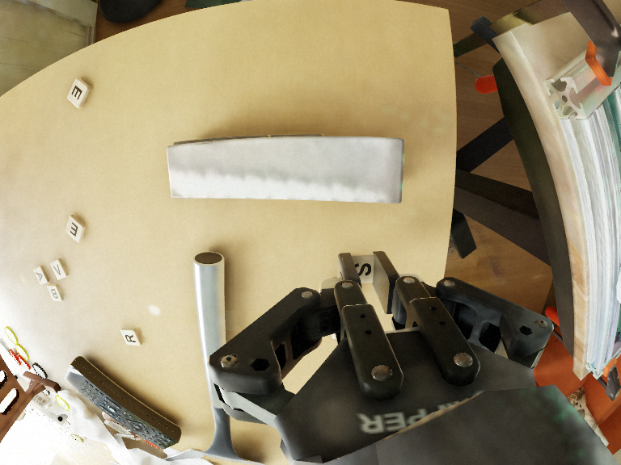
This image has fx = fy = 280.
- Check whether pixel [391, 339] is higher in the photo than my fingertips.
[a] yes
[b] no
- b
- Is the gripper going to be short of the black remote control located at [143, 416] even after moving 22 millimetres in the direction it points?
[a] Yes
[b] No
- b
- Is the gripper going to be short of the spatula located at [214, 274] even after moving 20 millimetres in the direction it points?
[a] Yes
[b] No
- b
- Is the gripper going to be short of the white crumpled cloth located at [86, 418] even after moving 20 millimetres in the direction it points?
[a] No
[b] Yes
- a
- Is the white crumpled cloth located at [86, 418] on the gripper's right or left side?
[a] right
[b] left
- b
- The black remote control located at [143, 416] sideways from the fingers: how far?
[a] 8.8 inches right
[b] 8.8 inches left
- b
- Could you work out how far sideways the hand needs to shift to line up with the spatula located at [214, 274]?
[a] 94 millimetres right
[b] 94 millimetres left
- b
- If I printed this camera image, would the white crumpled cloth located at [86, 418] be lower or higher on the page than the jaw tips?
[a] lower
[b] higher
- a
